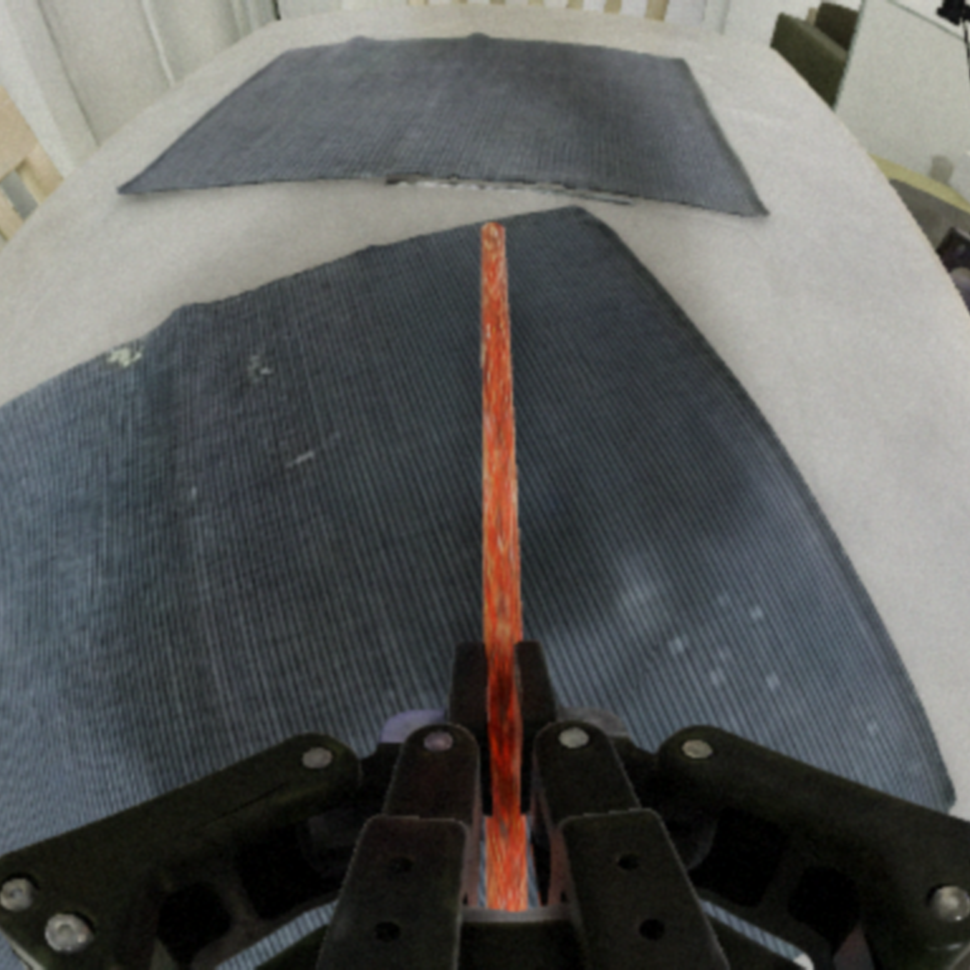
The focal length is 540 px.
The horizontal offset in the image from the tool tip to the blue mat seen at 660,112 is 131 millimetres to the right.
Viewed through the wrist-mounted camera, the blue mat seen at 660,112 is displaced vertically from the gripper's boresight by 295 millimetres up.
